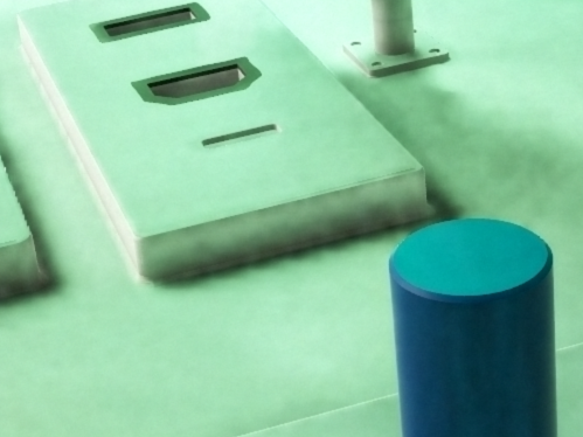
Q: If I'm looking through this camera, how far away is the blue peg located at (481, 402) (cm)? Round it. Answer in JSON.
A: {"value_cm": 16}
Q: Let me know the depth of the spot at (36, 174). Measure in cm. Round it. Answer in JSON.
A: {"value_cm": 30}
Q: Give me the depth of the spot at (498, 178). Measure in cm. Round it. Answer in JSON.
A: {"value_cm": 28}
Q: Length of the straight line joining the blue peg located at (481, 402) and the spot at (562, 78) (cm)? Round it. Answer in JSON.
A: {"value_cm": 17}
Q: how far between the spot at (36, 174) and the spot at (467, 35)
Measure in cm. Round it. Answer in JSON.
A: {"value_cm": 10}
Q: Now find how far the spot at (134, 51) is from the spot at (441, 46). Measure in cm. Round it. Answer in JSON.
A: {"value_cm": 6}
